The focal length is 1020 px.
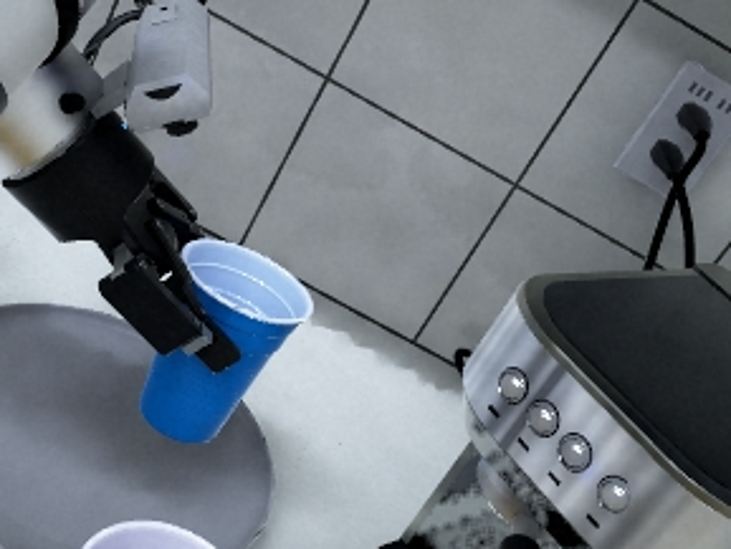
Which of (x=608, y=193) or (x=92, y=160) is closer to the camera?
(x=92, y=160)

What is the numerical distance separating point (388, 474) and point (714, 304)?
0.317 meters

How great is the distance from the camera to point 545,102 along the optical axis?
92.1 centimetres

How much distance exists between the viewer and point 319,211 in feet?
3.282

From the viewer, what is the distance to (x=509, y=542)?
20.47 inches

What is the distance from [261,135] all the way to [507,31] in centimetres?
25.0

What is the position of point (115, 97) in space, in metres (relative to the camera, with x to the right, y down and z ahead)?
(-0.134, -0.095, 0.551)

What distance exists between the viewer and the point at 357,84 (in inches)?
37.01

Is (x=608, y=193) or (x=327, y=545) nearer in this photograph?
(x=327, y=545)

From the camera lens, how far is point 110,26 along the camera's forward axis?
643 mm

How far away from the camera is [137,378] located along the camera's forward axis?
2.584 ft

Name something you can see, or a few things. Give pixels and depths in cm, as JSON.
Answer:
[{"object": "blue plastic cup", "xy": [261, 287], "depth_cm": 69.1}]

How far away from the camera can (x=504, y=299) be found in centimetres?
101.2

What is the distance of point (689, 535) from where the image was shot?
464 mm

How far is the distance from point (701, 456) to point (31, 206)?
37.6 centimetres

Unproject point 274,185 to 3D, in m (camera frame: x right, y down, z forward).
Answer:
(-0.089, -0.086, 0.996)

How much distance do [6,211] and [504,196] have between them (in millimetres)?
451

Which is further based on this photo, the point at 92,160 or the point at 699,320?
the point at 699,320
